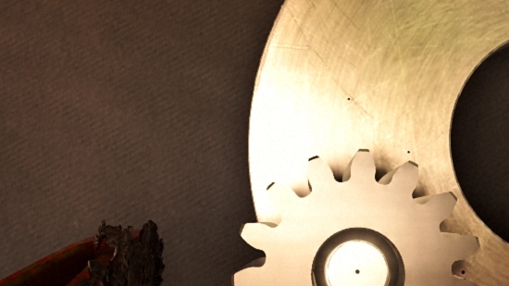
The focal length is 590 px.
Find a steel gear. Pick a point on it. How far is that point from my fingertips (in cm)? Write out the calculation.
Where the fingertips would meet: pixel (352, 279), depth ~ 9.3 cm
Steel gear: pixel (291, 279), depth ~ 9.9 cm
Ahead = object depth - fingertip depth = 9.9 - 9.3 = 0.6 cm
Right of the fingertips ~ -1.0 cm
Down from the fingertips ~ 0.1 cm
Straight-line distance = sqrt(ahead**2 + right**2 + down**2) = sqrt(0.6**2 + (-1.0)**2 + 0.1**2) = 1.2 cm
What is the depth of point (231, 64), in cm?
13.7
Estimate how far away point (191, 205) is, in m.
0.13
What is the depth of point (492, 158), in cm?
13.5
